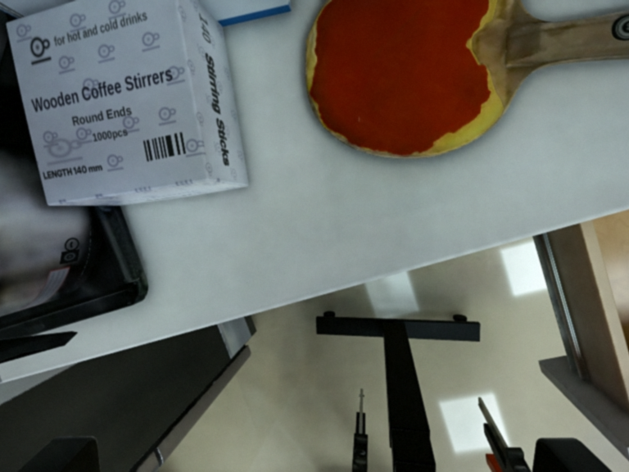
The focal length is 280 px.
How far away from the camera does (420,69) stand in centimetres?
21.4

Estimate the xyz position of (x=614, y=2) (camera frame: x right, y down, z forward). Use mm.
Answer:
(217, -168, 192)

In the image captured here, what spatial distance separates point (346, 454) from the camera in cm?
124.0

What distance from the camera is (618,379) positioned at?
28.8 cm

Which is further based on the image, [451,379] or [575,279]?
[451,379]

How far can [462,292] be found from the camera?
3.439ft

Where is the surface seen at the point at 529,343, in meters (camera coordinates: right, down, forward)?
(0.814, 0.406, 1.018)

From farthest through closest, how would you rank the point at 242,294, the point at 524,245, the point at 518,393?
the point at 518,393, the point at 524,245, the point at 242,294

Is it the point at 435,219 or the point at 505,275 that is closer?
the point at 435,219

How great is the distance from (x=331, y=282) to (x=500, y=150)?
0.592 feet

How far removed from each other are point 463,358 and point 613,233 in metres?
0.905

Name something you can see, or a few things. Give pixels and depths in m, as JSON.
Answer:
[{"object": "red ping pong paddle", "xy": [411, 66], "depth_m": 0.215}]

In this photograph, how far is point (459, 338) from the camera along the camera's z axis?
3.261ft

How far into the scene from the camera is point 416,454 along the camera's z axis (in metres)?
0.501

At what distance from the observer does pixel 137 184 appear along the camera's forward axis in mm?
220

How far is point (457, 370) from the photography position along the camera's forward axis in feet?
3.571

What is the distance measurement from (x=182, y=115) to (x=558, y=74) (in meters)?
0.283

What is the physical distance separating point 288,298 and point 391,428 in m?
0.476
